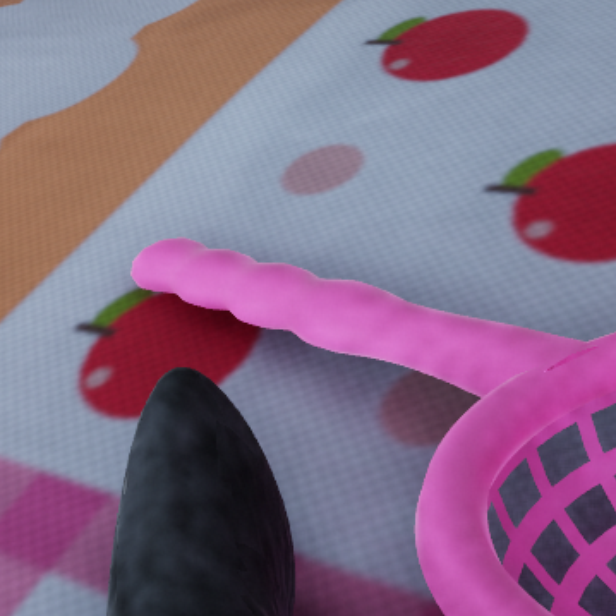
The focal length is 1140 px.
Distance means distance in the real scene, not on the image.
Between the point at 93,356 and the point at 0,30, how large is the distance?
0.518 ft

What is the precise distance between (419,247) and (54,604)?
7.2 centimetres

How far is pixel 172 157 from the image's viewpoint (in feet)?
0.682

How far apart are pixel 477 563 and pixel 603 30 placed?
0.149 m

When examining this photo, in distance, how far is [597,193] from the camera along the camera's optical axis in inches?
6.50

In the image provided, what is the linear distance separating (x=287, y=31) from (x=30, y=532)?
0.446 ft

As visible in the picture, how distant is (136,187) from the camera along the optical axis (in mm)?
202

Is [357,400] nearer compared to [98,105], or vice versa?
[357,400]

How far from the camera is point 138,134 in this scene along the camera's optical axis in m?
0.219

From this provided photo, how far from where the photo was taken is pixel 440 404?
0.138m

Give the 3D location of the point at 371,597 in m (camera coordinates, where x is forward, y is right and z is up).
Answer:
(0.118, 0.006, -0.030)

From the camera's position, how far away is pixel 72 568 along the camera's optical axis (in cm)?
13.2

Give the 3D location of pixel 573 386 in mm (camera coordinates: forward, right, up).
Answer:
(109, 25, -7)

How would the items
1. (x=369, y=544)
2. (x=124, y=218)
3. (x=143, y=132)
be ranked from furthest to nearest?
(x=143, y=132)
(x=124, y=218)
(x=369, y=544)

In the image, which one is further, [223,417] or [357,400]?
[357,400]

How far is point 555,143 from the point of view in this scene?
17.8cm

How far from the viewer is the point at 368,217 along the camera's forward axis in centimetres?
17.5

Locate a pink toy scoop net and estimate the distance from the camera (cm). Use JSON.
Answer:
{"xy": [503, 364], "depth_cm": 11.2}
